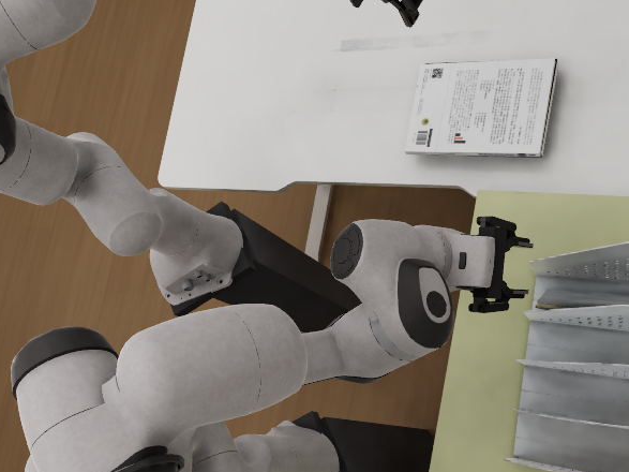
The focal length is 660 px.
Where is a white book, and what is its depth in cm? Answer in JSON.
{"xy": [487, 119], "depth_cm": 124.2}
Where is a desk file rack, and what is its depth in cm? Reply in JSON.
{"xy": [614, 353], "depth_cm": 111.4}
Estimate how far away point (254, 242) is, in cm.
143.5
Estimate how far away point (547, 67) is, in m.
1.210
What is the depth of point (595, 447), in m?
1.104
